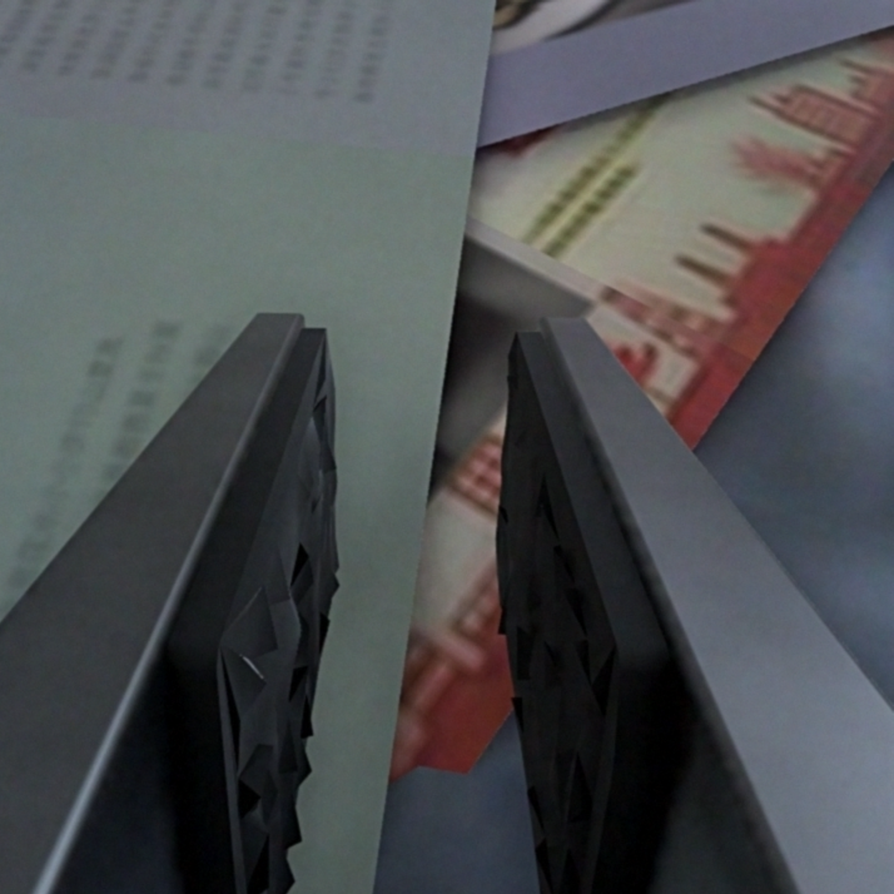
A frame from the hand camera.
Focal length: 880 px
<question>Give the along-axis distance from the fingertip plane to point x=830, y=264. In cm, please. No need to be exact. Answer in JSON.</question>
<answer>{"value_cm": 7}</answer>
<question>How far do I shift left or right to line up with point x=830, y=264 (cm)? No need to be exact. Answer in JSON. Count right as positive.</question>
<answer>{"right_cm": 6}</answer>
